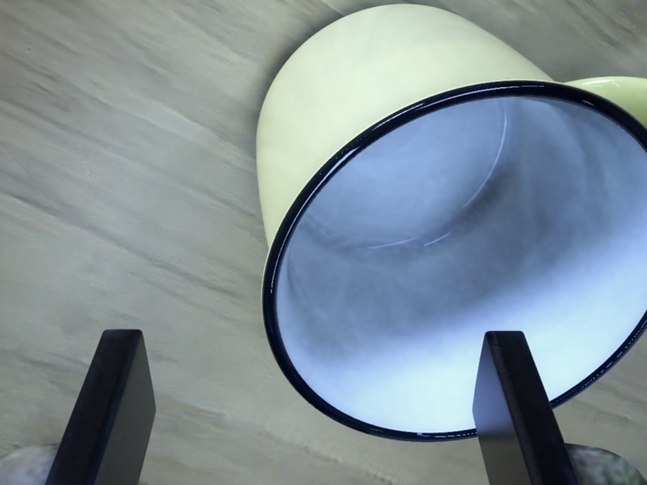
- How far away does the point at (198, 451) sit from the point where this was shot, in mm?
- ~298 millimetres
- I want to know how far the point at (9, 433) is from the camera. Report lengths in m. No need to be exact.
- ~0.28 metres
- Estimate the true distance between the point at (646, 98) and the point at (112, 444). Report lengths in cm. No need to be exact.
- ~17 centimetres
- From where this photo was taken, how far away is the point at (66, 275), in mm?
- ~244 millimetres
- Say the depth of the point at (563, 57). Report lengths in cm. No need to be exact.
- ~23 centimetres
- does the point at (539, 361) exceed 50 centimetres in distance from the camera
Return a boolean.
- false
